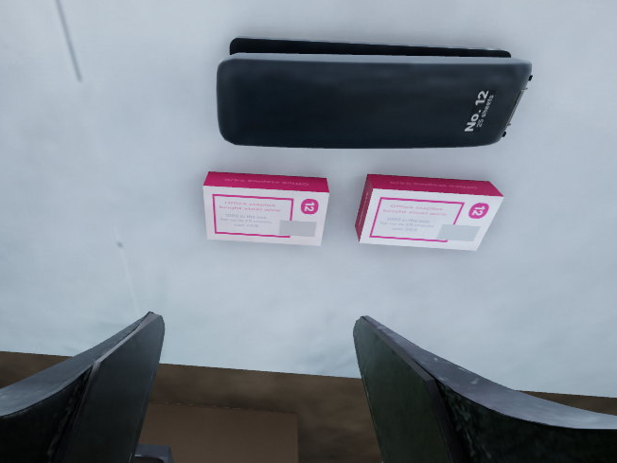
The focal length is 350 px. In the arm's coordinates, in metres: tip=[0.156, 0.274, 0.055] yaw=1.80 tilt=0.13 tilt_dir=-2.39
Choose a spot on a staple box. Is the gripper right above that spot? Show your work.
Staple box: at (460, 205)
Where the gripper would land: (266, 218)
Offset right in the image ≈ 0.101 m
Offset up in the image ≈ 0.014 m
Image right, in the arm's axes = (cos(yaw), sin(yaw)) = (cos(1.80), sin(1.80)) = (-0.227, 0.974)
Image up, in the arm's axes = (-sin(yaw), cos(yaw)) = (-0.974, -0.227)
Move = offset right × image right + offset up × image up = 0.101 × (-0.227, 0.974) + 0.014 × (-0.974, -0.227) = (-0.037, 0.095) m
New position = tip + move = (0.156, 0.274) + (-0.037, 0.095) = (0.119, 0.369) m
Distance to move = √((-0.037)² + 0.095²) = 0.102 m
Lined up (within 0.02 m)? 0.102 ≥ 0.02, so no
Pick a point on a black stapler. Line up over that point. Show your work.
Black stapler: at (248, 96)
Where the gripper would land: (266, 218)
Offset right in the image ≈ -0.007 m
Offset up in the image ≈ 0.074 m
Image right, in the arm's axes = (cos(yaw), sin(yaw)) = (cos(1.80), sin(1.80)) = (-0.227, 0.974)
Image up, in the arm's axes = (-sin(yaw), cos(yaw)) = (-0.974, -0.227)
Move = offset right × image right + offset up × image up = -0.007 × (-0.227, 0.974) + 0.074 × (-0.974, -0.227) = (-0.070, -0.024) m
New position = tip + move = (0.156, 0.274) + (-0.070, -0.024) = (0.086, 0.250) m
Distance to move = √((-0.070)² + (-0.024)²) = 0.074 m
Lined up to begin with (within 0.02 m)? 0.074 ≥ 0.02, so no
